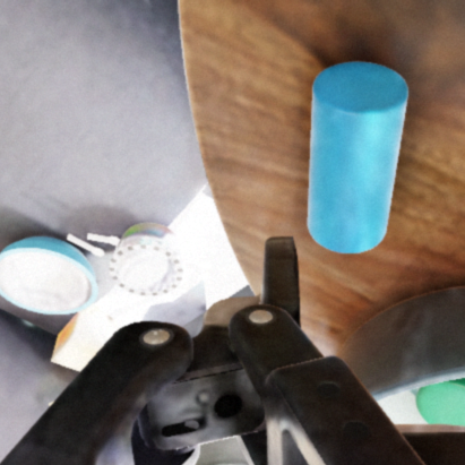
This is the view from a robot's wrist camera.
**Is the gripper going to be short of the blue cylinder block at (345, 137) even after moving 2 centimeters in the direction it points?**
Yes.

**If the gripper moves 5.2 centimeters in the direction it points, is it still short of the point at (419, 101), or not?**
Yes.

**need to line the fingers up with the point at (419, 101), which way, left or right?**
Right.

**Relative to the gripper, how far over to the left or right is the blue cylinder block at (345, 137)?**
0.8 centimeters left.

